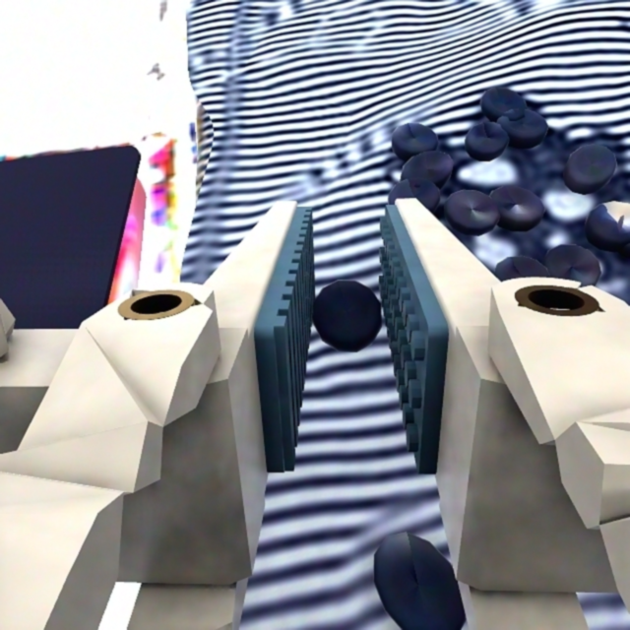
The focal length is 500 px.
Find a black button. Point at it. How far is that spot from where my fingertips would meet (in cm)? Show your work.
Where the fingertips would meet: at (346, 254), depth ≈ 10.0 cm
Black button: at (345, 316), depth ≈ 10.3 cm
Forward = object depth - fingertip depth = 10.3 - 10.0 = 0.3 cm
Right of the fingertips ≈ 0.0 cm
Down from the fingertips ≈ 1.2 cm
Distance = sqrt(forward^2 + right^2 + down^2) = sqrt(0.3^2 + 0.0^2 + 1.2^2) = 1.2 cm
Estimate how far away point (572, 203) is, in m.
0.139
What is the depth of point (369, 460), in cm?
10.8
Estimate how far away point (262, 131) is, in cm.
17.1
